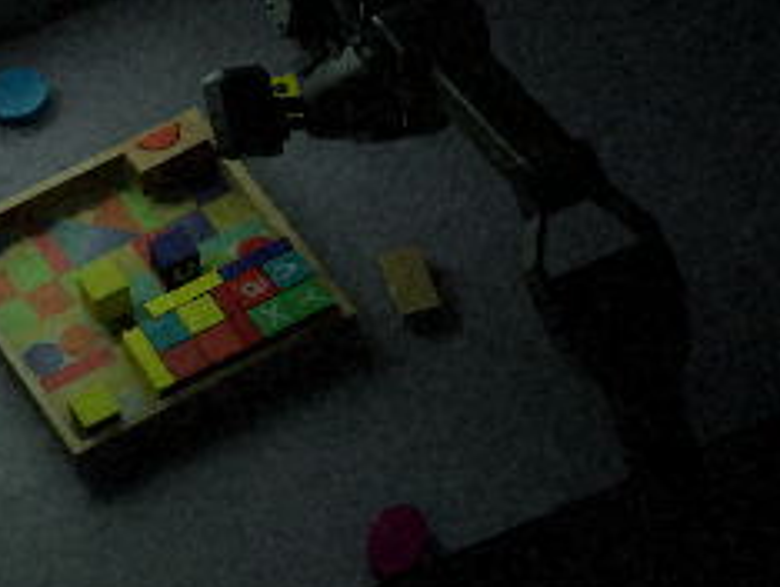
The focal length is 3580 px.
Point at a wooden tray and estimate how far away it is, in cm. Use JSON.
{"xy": [85, 218], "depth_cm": 271.0}
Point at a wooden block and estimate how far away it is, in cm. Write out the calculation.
Position in the image: (151, 171)
Endpoints: (127, 176), (206, 136)
Size in pixels = sqrt((206 - 127)^2 + (176 - 136)^2) = 89 px
Real size ≈ 6.7 cm
Distance from the camera = focal length * real size / size in pixels = 3580 * 6.7 / 89 = 269.5 cm
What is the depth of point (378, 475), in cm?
253.5
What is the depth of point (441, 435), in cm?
255.0
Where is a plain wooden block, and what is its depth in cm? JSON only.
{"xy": [398, 268], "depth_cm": 263.1}
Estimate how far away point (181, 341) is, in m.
2.588
